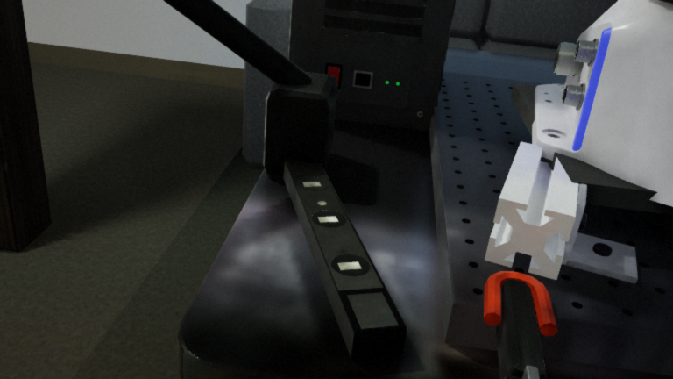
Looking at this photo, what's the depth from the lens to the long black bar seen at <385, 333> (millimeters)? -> Depth: 291 millimetres.
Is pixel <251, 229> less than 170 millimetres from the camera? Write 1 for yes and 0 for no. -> 0
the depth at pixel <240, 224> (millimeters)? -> Pixel <240, 224> sits about 401 millimetres away.
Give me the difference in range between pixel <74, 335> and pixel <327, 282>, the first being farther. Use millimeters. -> Looks like 1009 millimetres.
